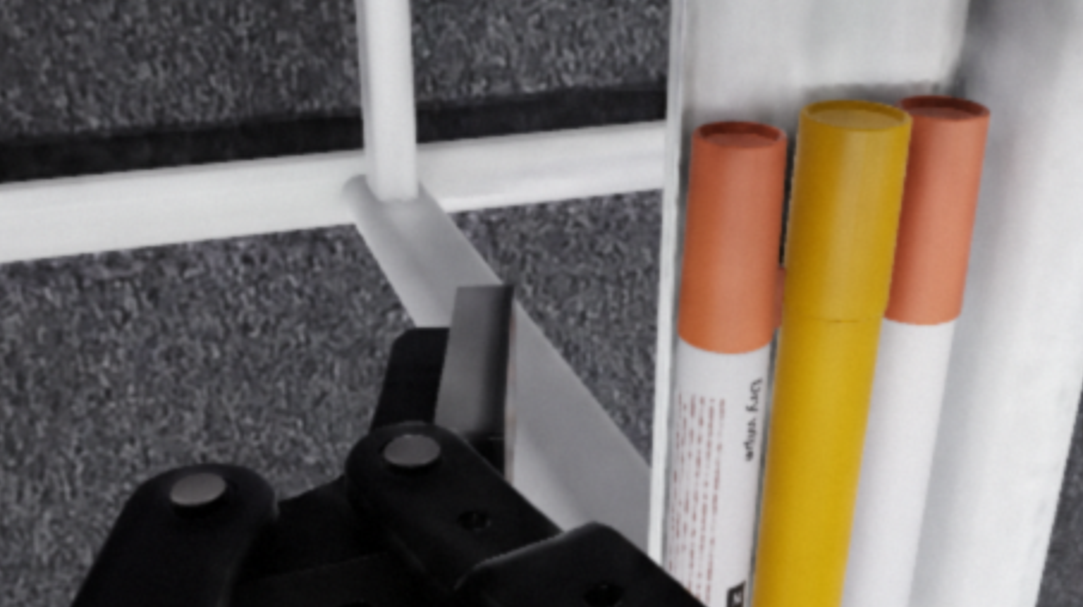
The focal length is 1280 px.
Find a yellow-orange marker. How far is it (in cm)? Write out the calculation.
Position in the image: (806, 433)
Edge pixels: (765, 472), (858, 485)
Size in pixels = √((858 − 765)² + (485 − 472)²) = 94 px
Real size ≈ 1.9 cm
Distance = focal length × real size ÷ size in pixels = 1280 × 1.9 ÷ 94 = 25.9 cm
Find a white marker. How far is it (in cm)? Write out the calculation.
Position in the image: (711, 526)
Edge pixels: (669, 482), (757, 490)
Size in pixels = √((757 − 669)² + (490 − 482)²) = 88 px
Real size ≈ 1.8 cm
Distance = focal length × real size ÷ size in pixels = 1280 × 1.8 ÷ 88 = 26.2 cm
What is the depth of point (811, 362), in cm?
25.2
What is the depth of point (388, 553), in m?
0.108
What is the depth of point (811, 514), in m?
0.266
